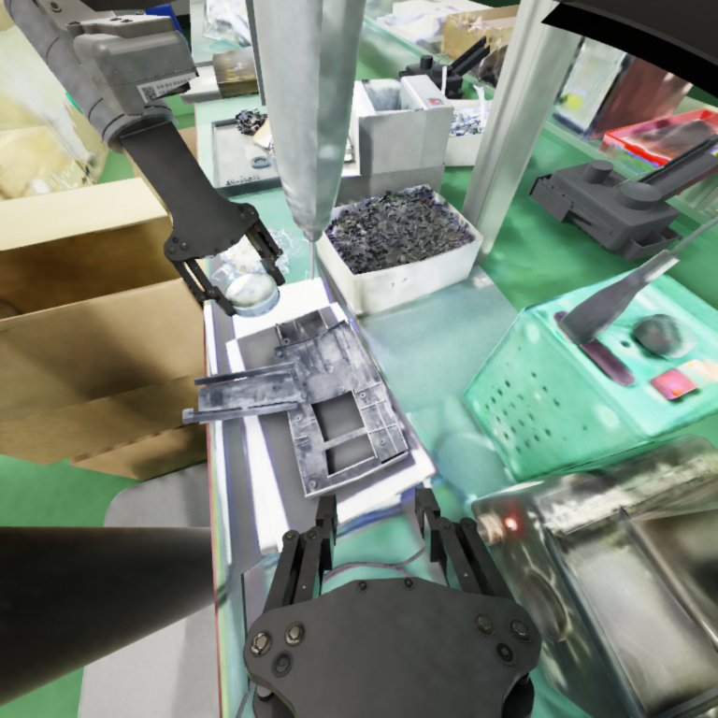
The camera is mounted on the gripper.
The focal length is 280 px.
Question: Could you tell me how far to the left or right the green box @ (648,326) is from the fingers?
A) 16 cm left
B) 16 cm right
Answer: B

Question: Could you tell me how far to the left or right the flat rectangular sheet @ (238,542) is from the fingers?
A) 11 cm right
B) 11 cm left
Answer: B

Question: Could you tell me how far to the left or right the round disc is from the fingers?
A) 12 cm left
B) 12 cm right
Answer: A

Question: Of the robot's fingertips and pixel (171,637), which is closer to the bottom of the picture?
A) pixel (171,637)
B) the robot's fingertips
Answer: A

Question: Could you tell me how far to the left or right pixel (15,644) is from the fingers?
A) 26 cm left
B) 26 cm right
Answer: A

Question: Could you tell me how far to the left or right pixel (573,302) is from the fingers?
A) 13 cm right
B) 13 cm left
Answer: A

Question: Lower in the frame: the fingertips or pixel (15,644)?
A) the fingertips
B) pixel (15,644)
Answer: B

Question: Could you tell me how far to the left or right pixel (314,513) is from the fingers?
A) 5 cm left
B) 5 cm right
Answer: A

